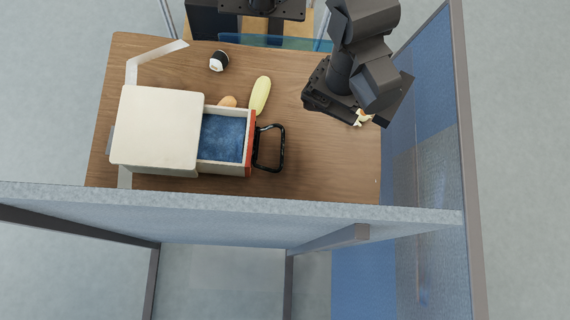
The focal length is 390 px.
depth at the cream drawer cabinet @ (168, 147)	0.698 metres.
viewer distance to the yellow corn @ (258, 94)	0.815 metres.
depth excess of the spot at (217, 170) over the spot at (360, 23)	0.307 metres.
